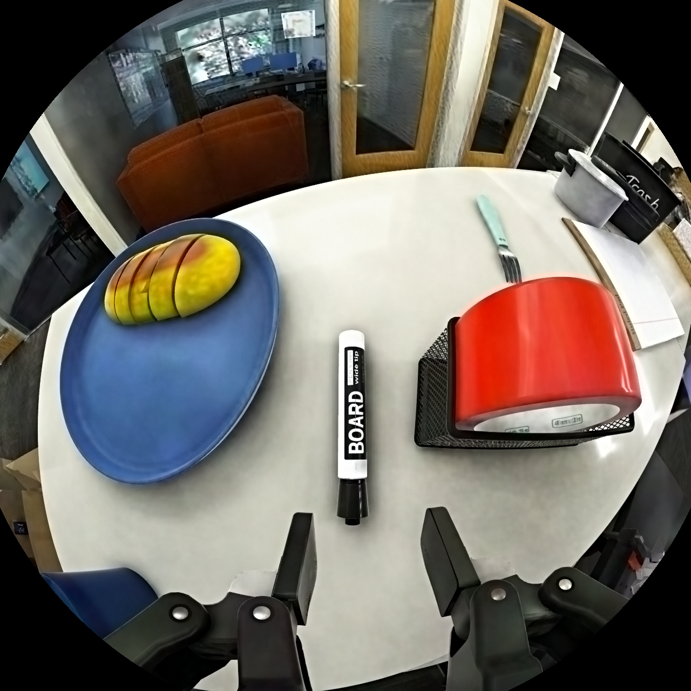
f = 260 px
Operator: If I drew a straight line from the red tape roll seen at (x=569, y=323) to the black wire mesh holder seen at (x=595, y=434), how long would it be? Use a full sentence.
Robot: The distance of the red tape roll seen at (x=569, y=323) from the black wire mesh holder seen at (x=595, y=434) is about 8.6 cm.
Operator: Relative to the camera, is the black wire mesh holder seen at (x=595, y=434) farther off than the red tape roll seen at (x=569, y=323)? Reply YES or NO.
Robot: YES.
Operator: Tell which is farther away: pixel (x=193, y=595) or the grey pot seen at (x=584, y=203). Use a full sentence.
Robot: Between pixel (x=193, y=595) and the grey pot seen at (x=584, y=203), the more distant from the lens is the grey pot seen at (x=584, y=203).
Operator: how far away is the white notepad seen at (x=632, y=278) from the camera in this shot
Use a full sentence.
Robot: In this image, the depth of the white notepad seen at (x=632, y=278) is roughly 22.2 cm.
Operator: Which is the far one, pixel (x=382, y=340) or pixel (x=243, y=454)? Use a full sentence.
Robot: Comparing pixel (x=243, y=454) and pixel (x=382, y=340), the more distant object is pixel (x=382, y=340).
Operator: Distance of pixel (x=500, y=211) from the lens? Use a full sentence.
Robot: The z-distance from the camera to pixel (x=500, y=211) is 25.7 cm.
Operator: is the camera less than 8 cm away from pixel (x=114, y=423)
Reply YES or NO.
Robot: NO.
